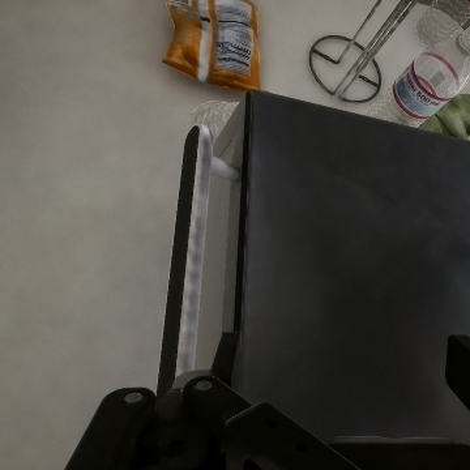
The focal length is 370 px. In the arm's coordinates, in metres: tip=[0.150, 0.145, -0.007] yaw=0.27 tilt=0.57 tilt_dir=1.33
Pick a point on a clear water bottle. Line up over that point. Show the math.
Clear water bottle: pixel (421, 97)
Where the gripper would land: (295, 346)
Error right in the image ≈ 0.189 m
Error up in the image ≈ 0.283 m
Image right, in the arm's axes = (cos(yaw), sin(yaw)) = (cos(0.27), sin(0.27)) = (0.964, 0.267)
Image up, in the arm's axes = (-sin(yaw), cos(yaw)) = (-0.267, 0.964)
Move = error right · image right + error up · image up = 0.189 · (0.964, 0.267) + 0.283 · (-0.267, 0.964) = (0.107, 0.323) m
Goal = tip + move = (0.150, 0.145) + (0.107, 0.323) = (0.257, 0.468) m
Distance to move = √(0.107² + 0.323²) = 0.340 m
Lined up before the move (within 0.02 m)? 0.340 ≥ 0.02, so no
